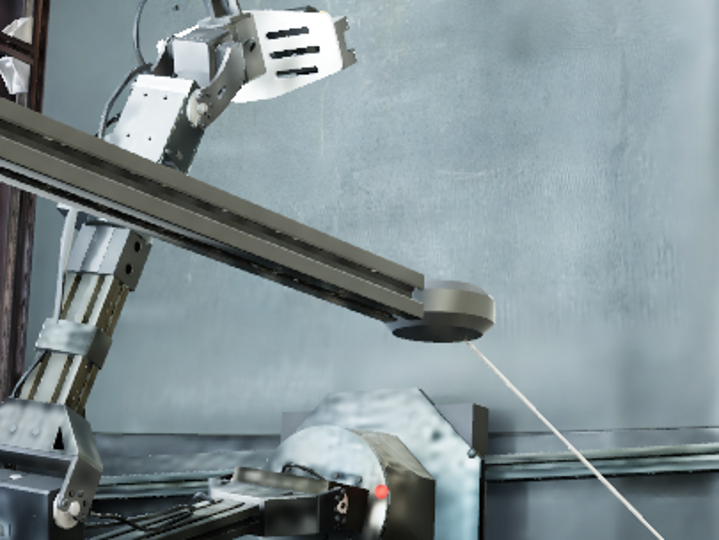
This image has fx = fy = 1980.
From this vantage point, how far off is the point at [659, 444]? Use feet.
Around 5 feet.
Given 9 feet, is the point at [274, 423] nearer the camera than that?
yes
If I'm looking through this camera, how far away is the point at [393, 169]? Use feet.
Approximately 6 feet.
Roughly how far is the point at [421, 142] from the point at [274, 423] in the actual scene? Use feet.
They're about 1 foot apart.
